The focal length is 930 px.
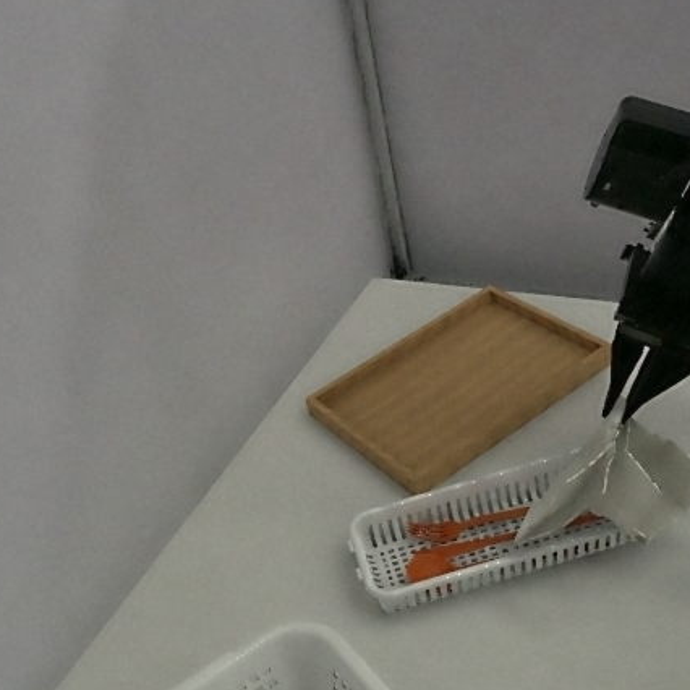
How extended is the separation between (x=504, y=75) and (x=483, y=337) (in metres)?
0.300

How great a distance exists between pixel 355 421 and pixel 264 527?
16.2cm

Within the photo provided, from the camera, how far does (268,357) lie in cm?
104.2

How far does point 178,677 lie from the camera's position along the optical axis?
0.787 meters

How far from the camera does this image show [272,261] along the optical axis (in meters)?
1.026

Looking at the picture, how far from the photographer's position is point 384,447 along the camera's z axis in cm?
96.3

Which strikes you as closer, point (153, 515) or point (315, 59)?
point (153, 515)

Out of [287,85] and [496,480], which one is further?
[287,85]

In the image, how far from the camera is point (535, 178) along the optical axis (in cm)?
114.4

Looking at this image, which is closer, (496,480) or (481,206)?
(496,480)

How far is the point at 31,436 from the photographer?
0.741 m

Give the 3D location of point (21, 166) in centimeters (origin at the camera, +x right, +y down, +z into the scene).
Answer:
(-24.5, -13.5, 70.1)

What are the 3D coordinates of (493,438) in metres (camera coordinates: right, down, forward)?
(0.150, 0.095, 0.940)

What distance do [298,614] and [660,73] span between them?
0.671 m

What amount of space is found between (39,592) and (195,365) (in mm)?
268

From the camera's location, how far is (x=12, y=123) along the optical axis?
68.8 centimetres

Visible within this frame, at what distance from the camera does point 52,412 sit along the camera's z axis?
2.489ft

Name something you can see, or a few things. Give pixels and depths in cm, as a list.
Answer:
- small white tray (551, 462): 86.2 cm
- wooden tray (472, 447): 92.5 cm
- white napkin (613, 481): 73.5 cm
